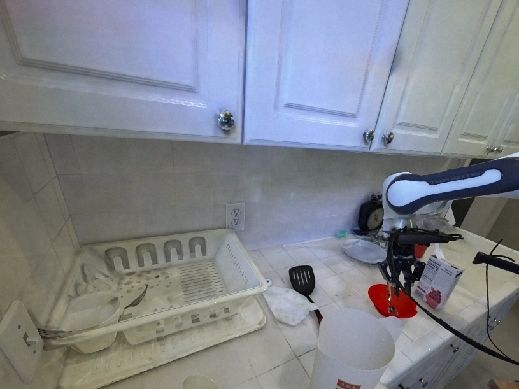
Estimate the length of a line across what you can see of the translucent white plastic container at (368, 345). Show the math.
Actual size ≈ 11.8 cm
Edges: (314, 362), (382, 375)
Size in pixels = √((382 − 314)² + (375 − 362)²) = 69 px
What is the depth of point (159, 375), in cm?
49.0
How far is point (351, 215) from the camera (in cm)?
119.9
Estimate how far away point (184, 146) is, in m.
0.676
